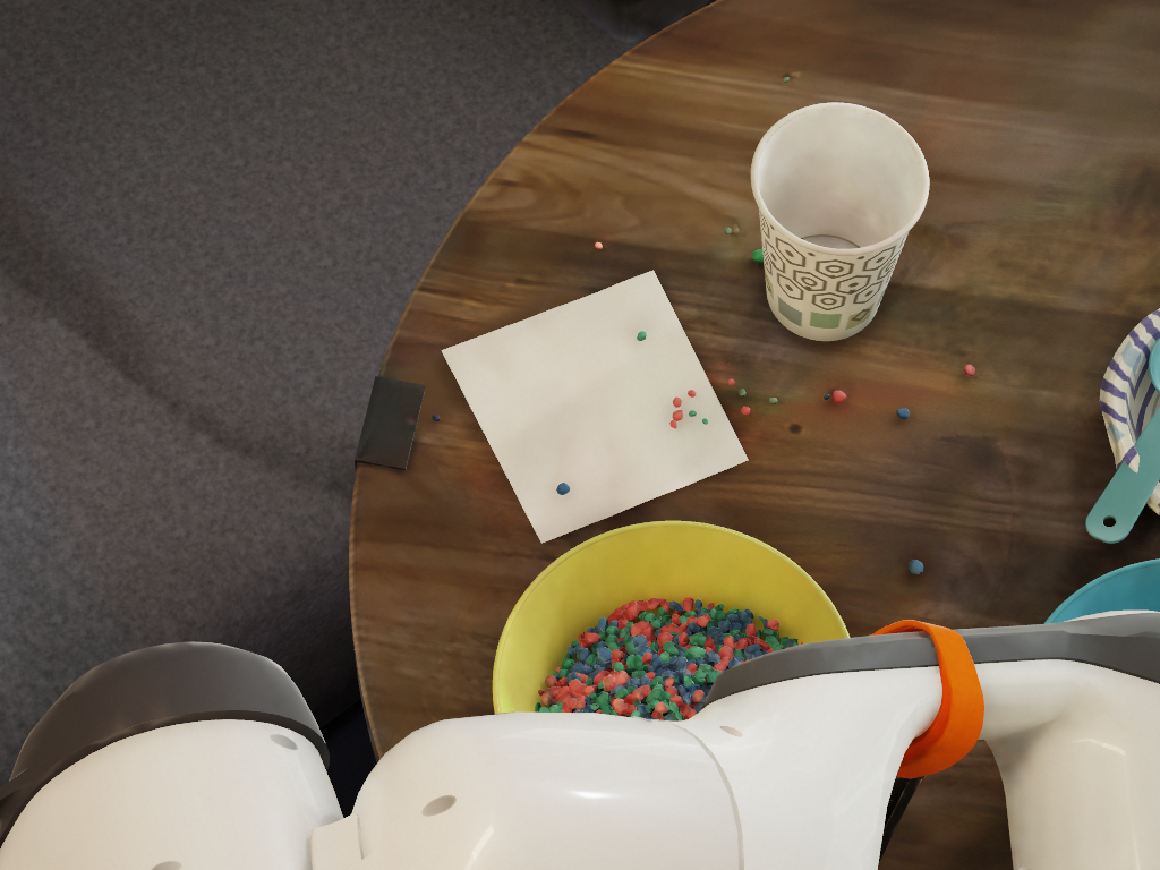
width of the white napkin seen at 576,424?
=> 0.12 meters
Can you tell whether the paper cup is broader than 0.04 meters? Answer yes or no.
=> yes
